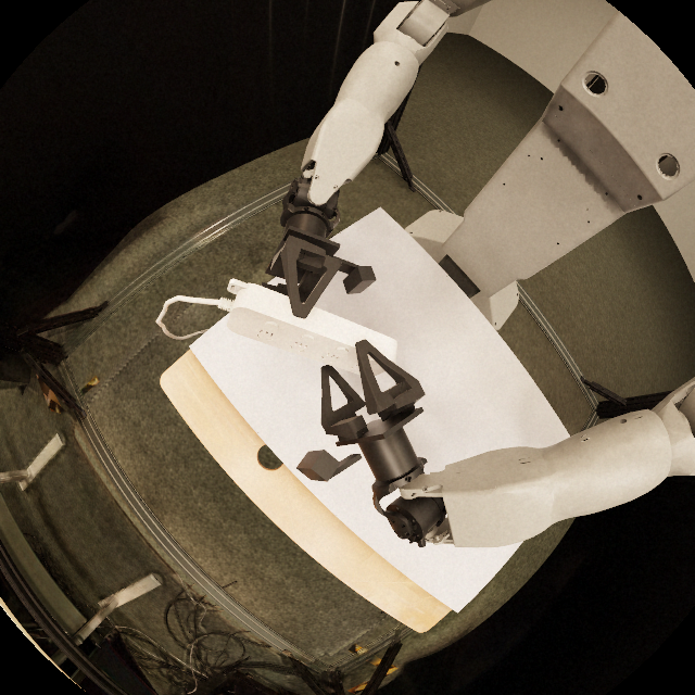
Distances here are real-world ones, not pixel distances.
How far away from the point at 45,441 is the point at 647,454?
6.311ft

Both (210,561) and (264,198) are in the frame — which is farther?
(264,198)

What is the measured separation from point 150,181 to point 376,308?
1.303 metres

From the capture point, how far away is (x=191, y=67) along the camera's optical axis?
2.227ft

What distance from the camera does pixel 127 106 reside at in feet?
2.131

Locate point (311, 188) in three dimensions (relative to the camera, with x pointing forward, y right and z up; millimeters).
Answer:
(366, -50, 217)

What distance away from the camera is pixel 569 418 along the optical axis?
1334 millimetres

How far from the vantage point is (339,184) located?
0.374 meters

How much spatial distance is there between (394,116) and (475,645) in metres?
2.769

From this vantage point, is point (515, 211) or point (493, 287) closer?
point (515, 211)

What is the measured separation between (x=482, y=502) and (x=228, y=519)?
42.22 inches

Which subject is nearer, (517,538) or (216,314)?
(517,538)

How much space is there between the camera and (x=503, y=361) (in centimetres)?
59.0

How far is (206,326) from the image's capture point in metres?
1.127

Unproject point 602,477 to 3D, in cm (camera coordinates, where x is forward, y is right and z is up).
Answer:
(20.4, 25.9, -13.2)

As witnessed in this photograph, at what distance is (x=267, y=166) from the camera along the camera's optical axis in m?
1.353

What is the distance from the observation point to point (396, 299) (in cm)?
57.7
